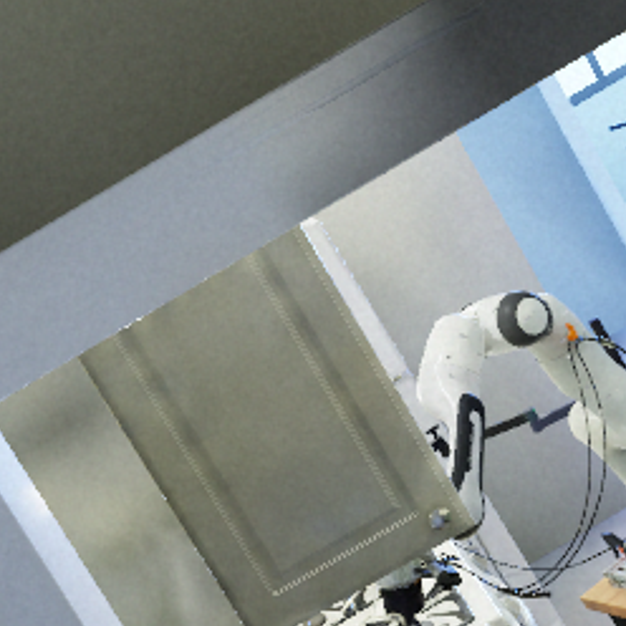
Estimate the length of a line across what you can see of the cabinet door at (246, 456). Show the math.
True span ~ 37.5 cm
Edges: (169, 502), (388, 374)
Span in pixels = sqrt((388 - 169)**2 + (502 - 374)**2) = 254 px
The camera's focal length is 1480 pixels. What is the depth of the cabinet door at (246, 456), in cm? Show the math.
Depth = focal length * true span / span in pixels = 1480 * 37.5 / 254 = 218.5 cm
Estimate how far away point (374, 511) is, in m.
2.19
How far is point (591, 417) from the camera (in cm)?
285.2
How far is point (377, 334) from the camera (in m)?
4.47
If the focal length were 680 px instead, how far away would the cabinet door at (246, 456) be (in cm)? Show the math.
Depth = focal length * true span / span in pixels = 680 * 37.5 / 254 = 100.4 cm
